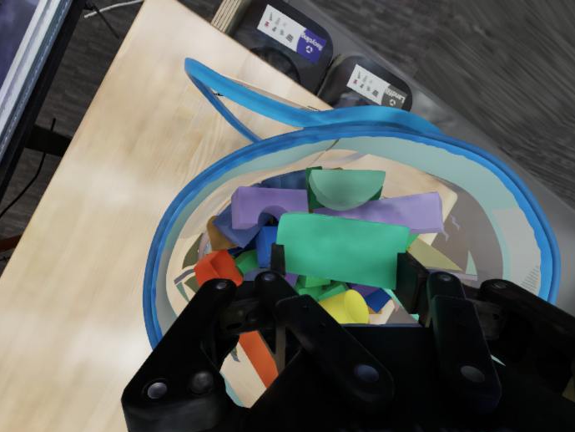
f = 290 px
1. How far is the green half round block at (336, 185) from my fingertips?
0.142 metres
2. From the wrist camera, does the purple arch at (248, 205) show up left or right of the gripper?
left
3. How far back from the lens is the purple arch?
0.276 metres
